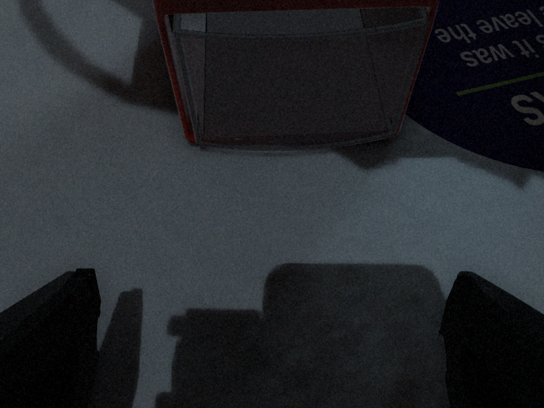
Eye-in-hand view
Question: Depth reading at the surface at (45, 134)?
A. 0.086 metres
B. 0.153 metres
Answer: B

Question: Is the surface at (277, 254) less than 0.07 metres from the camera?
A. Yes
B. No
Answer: B

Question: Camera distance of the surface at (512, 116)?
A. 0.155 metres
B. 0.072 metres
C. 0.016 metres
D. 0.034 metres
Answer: A

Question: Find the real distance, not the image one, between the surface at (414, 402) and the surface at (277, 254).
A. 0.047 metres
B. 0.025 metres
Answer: A

